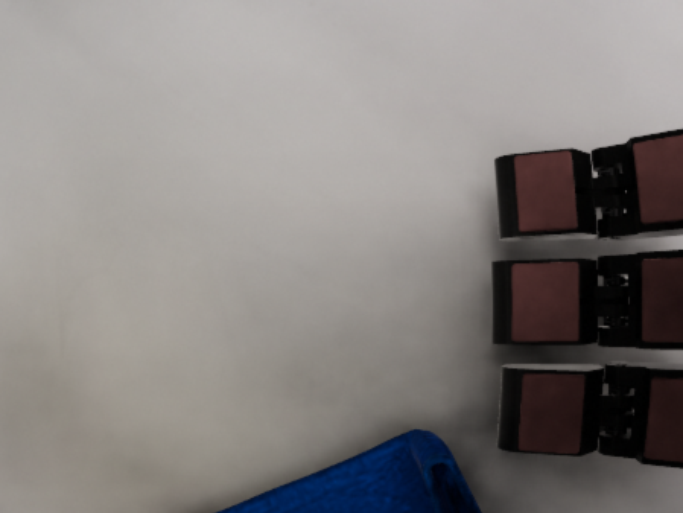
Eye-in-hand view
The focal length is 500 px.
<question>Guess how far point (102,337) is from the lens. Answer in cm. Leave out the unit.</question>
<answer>16.6</answer>
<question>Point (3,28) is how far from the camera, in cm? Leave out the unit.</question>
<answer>19.7</answer>
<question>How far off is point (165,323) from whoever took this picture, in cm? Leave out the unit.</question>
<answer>16.7</answer>
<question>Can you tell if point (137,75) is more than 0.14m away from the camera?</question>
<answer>Yes</answer>
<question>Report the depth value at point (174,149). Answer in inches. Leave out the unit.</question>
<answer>7.1</answer>
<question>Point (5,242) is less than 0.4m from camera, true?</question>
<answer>Yes</answer>
